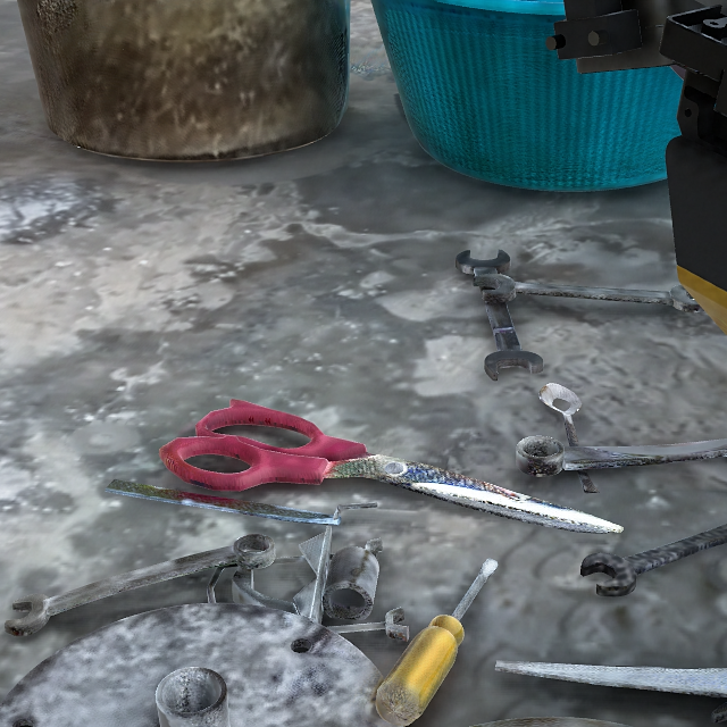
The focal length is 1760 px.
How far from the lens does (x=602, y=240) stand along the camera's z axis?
105.6 centimetres

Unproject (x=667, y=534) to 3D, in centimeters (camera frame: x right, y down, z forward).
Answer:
(13.1, 7.4, 76.2)

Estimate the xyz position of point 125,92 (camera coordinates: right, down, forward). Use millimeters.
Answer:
(-155, -176, 1145)

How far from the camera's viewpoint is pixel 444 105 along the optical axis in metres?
1.093

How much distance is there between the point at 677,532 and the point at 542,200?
1.256ft

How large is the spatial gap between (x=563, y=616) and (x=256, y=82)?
54.0 centimetres

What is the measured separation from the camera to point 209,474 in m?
0.792

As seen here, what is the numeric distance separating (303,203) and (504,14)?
0.180m

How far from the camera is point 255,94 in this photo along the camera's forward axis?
115.0cm

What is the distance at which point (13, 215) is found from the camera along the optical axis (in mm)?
1097

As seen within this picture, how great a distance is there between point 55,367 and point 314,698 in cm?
32.9

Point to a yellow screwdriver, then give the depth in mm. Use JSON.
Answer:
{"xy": [406, 688], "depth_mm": 637}

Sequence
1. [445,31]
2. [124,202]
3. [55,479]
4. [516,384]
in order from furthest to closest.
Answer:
[124,202], [445,31], [516,384], [55,479]

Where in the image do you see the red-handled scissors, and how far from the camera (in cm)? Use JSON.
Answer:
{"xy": [412, 476], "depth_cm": 79.8}

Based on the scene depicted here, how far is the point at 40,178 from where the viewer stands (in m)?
1.149

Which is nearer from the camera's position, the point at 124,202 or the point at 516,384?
the point at 516,384

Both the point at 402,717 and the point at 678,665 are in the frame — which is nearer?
the point at 402,717

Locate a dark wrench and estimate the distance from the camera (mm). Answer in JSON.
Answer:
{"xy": [501, 331], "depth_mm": 931}

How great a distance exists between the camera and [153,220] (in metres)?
1.095

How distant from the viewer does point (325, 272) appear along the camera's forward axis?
3.341ft
